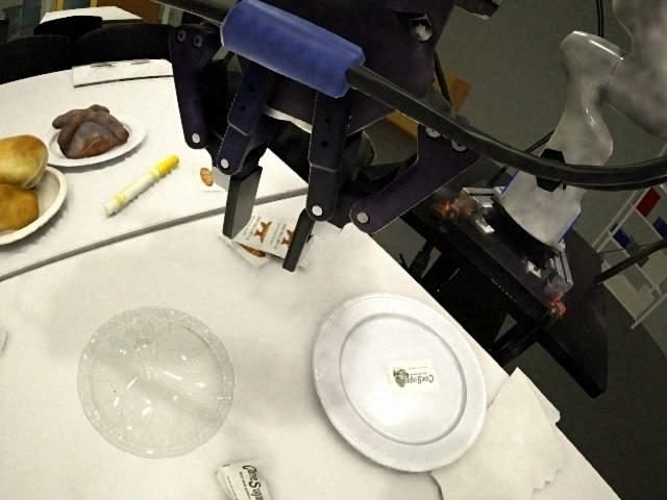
Range to the cane sugar sachet located at (230, 475)? Tell me briefly. Answer: About 16.3 centimeters.
Could you estimate how far the yellow writing implement located at (107, 208) is from the camera? Tell me briefly. Answer: Its depth is about 28.0 centimeters.
Find the depth of the surface at (387, 402). Tell me briefly. Answer: Its depth is about 25.1 centimeters.
distance camera the surface at (357, 354)
Tell me briefly. Answer: Roughly 27.9 centimeters.
Given the clear domed lid located at (182, 385) and the white plate located at (394, 430), return the one closer to the camera. Tell me briefly. Answer: The clear domed lid is in front.
Range to the surface at (237, 130)? Tell me briefly. Answer: Around 11.8 centimeters.
Camera distance of the surface at (495, 385)? Tell me briefly. Answer: I'd estimate 30.2 centimeters.
I'm trying to figure out if the surface at (354, 114) or the surface at (131, 231) is closer to the camera. Which? Tell me briefly. Answer: The surface at (354, 114) is the nearer one.
